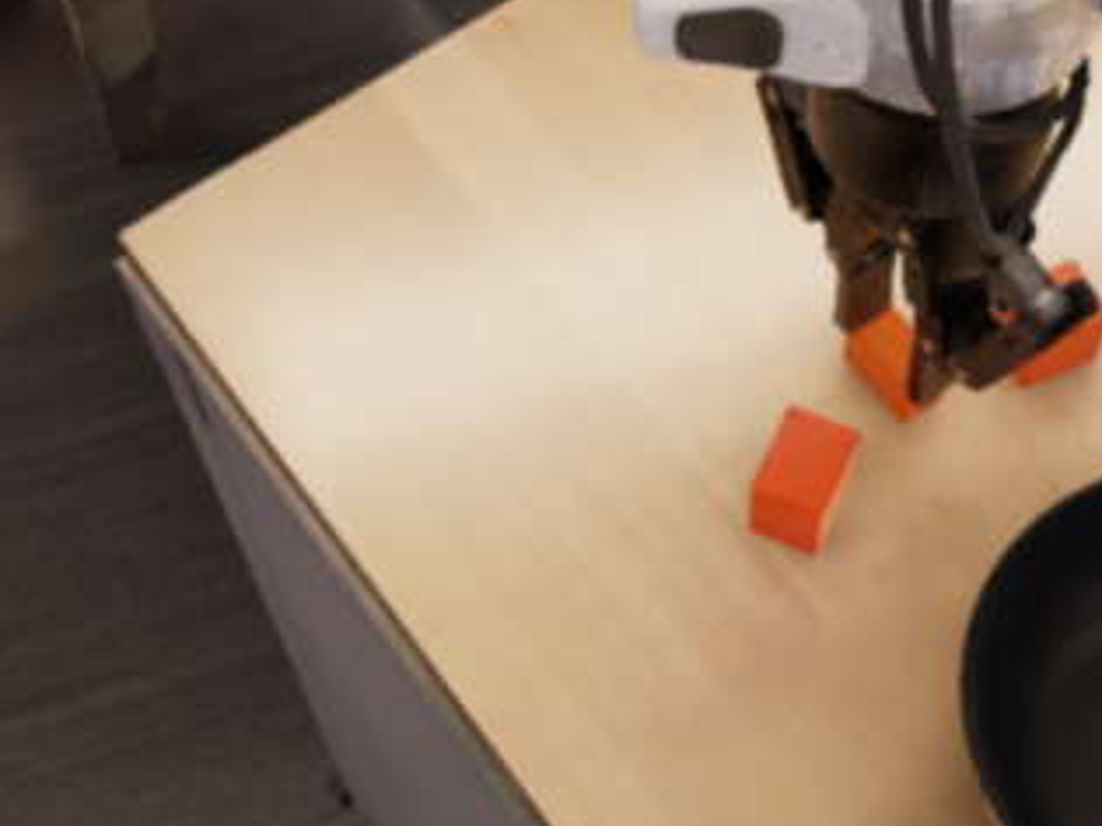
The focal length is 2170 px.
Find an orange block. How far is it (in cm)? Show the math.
Position in the image: (799, 449)
Endpoints: (777, 541), (825, 420)
Apparent span = sqrt((825 - 777)^2 + (541 - 420)^2) = 130 px
Real span ≈ 4.8 cm
Distance from the camera = focal length * real span / apparent span = 2170 * 4.8 / 130 = 80.1 cm
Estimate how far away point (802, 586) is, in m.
0.785
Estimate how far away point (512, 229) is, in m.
0.861
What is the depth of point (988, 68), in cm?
57.7
